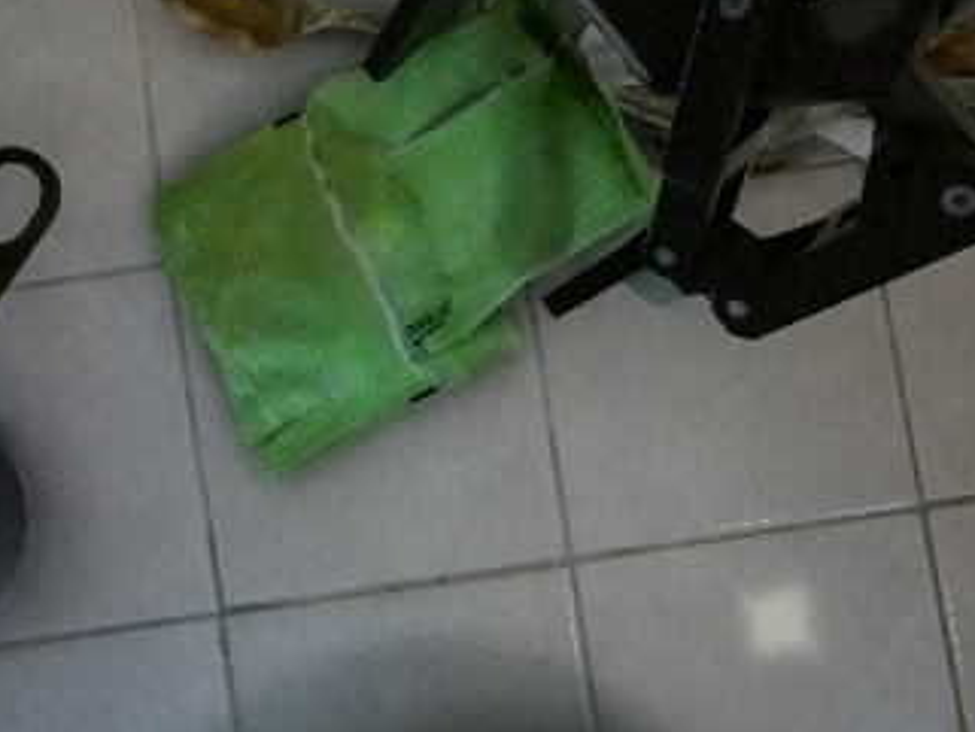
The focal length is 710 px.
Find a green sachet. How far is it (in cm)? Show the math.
Pixel: (478, 165)
Opposite edges: (415, 54), (548, 269)
Apparent size = √((548 − 415)² + (269 − 54)²) = 253 px
Real size ≈ 7.3 cm
Depth = focal length × real size ÷ apparent size = 710 × 7.3 ÷ 253 = 20.5 cm
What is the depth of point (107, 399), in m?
0.228
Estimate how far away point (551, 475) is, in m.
0.225
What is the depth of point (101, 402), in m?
0.228
